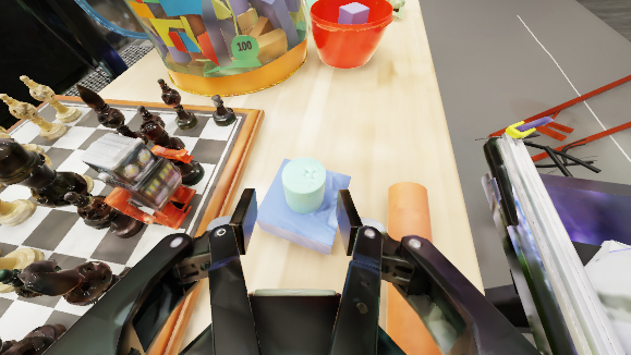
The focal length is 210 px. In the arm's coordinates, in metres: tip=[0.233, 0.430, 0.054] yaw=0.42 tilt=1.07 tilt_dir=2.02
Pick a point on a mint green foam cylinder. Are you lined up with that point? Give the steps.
Mint green foam cylinder: pixel (307, 181)
Where the gripper would land if lowered straight down: (299, 223)
Offset right in the image: about 0.008 m
Offset up in the image: about 0.020 m
Image right, in the arm's axes = (cos(yaw), sin(yaw)) = (cos(0.42), sin(0.42)) = (0.913, 0.408)
Image up, in the arm's axes = (-sin(yaw), cos(yaw)) = (-0.408, 0.913)
Move = offset right * image right + offset up * image up = 0.008 * (0.913, 0.408) + 0.020 * (-0.408, 0.913) = (-0.001, 0.022) m
Goal = tip + move = (0.233, 0.430) + (-0.001, 0.022) = (0.232, 0.452) m
Length of the move = sqrt((-0.001)^2 + 0.022^2) = 0.022 m
Lined up (within 0.02 m)? 0.022 >= 0.02, so no
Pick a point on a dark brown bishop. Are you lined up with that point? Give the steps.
Dark brown bishop: pixel (116, 115)
Where the gripper would land if lowered straight down: (299, 223)
Offset right in the image: about -0.208 m
Offset up in the image: about 0.117 m
Image right, in the arm's axes = (cos(yaw), sin(yaw)) = (cos(0.42), sin(0.42)) = (0.913, 0.408)
Image up, in the arm's axes = (-sin(yaw), cos(yaw)) = (-0.408, 0.913)
Move = offset right * image right + offset up * image up = -0.208 * (0.913, 0.408) + 0.117 * (-0.408, 0.913) = (-0.238, 0.022) m
Goal = tip + move = (0.233, 0.430) + (-0.238, 0.022) = (-0.005, 0.452) m
Length of the move = sqrt((-0.238)^2 + 0.022^2) = 0.239 m
Lined up (within 0.02 m)? 0.239 >= 0.02, so no
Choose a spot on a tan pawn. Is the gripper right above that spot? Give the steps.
Tan pawn: pixel (32, 112)
Where the gripper would land if lowered straight down: (299, 223)
Offset right in the image: about -0.334 m
Offset up in the image: about 0.138 m
Image right, in the arm's axes = (cos(yaw), sin(yaw)) = (cos(0.42), sin(0.42)) = (0.913, 0.408)
Image up, in the arm's axes = (-sin(yaw), cos(yaw)) = (-0.408, 0.913)
Move = offset right * image right + offset up * image up = -0.334 * (0.913, 0.408) + 0.138 * (-0.408, 0.913) = (-0.361, -0.010) m
Goal = tip + move = (0.233, 0.430) + (-0.361, -0.010) = (-0.128, 0.420) m
Length of the move = sqrt((-0.361)^2 + (-0.010)^2) = 0.361 m
Lined up (within 0.02 m)? 0.361 >= 0.02, so no
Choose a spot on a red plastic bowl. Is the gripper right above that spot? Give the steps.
Red plastic bowl: pixel (352, 40)
Where the gripper would land if lowered straight down: (299, 223)
Offset right in the image: about 0.085 m
Offset up in the image: about 0.289 m
Image right, in the arm's axes = (cos(yaw), sin(yaw)) = (cos(0.42), sin(0.42)) = (0.913, 0.408)
Image up, in the arm's axes = (-sin(yaw), cos(yaw)) = (-0.408, 0.913)
Move = offset right * image right + offset up * image up = 0.085 * (0.913, 0.408) + 0.289 * (-0.408, 0.913) = (-0.040, 0.299) m
Goal = tip + move = (0.233, 0.430) + (-0.040, 0.299) = (0.193, 0.729) m
Length of the move = sqrt((-0.040)^2 + 0.299^2) = 0.302 m
Lined up (within 0.02 m)? 0.302 >= 0.02, so no
